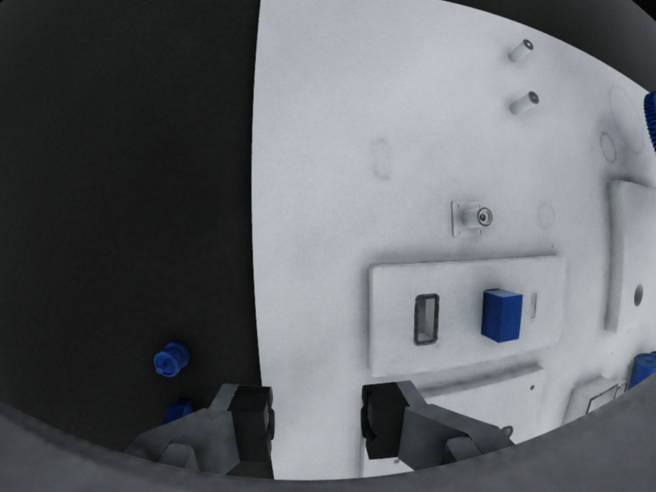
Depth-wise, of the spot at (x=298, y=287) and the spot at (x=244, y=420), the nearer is the spot at (x=244, y=420).
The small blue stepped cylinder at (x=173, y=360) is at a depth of 11.8 centimetres.
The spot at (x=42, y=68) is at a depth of 12.1 centimetres.
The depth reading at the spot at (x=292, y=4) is 12.7 centimetres.
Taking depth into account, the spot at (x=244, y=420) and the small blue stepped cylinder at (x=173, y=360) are 7.5 centimetres apart.
